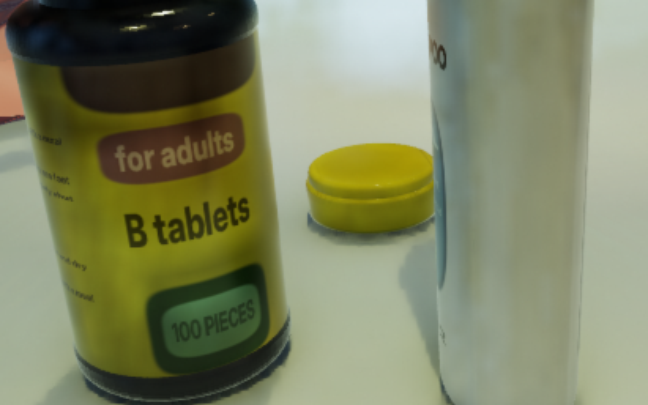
distance from the surface at (133, 252) to the white bottle at (527, 234) (cm) = 7.7
the white bottle at (527, 234) observed depth (cm) = 16.6
the surface at (536, 46)-to-surface at (133, 252) depth gap (cm) = 3.6
